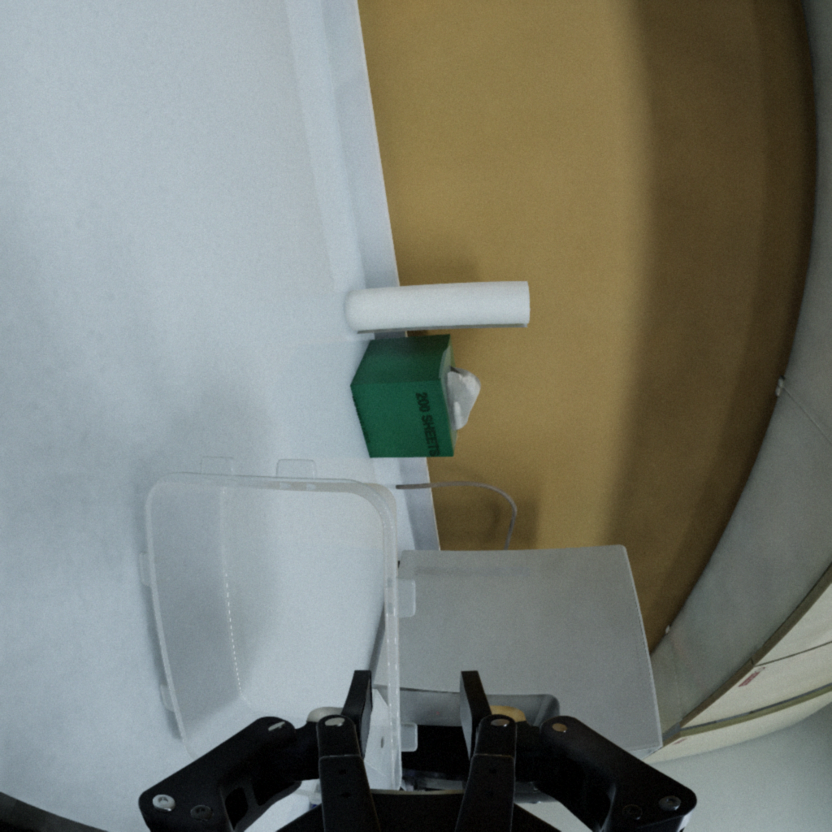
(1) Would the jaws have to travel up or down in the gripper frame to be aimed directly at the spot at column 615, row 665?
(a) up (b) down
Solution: (b)
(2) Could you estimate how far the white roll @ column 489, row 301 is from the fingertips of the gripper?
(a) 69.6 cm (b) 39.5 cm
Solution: (b)
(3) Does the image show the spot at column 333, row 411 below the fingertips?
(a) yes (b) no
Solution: (b)
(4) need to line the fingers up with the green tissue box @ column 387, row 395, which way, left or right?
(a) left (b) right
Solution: (a)
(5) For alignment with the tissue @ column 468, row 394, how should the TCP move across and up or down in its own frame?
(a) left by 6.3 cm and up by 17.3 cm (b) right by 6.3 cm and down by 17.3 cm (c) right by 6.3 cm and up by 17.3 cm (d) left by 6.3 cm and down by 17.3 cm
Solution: (c)
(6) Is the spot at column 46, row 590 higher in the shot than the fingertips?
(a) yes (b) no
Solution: (a)
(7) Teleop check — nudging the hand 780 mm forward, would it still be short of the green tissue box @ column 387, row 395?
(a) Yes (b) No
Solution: (b)
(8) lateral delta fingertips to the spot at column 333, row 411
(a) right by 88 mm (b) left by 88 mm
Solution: (b)
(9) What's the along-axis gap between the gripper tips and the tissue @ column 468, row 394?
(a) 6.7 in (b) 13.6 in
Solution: (b)
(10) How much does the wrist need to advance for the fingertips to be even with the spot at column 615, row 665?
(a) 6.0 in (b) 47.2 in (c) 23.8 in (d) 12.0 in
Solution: (d)
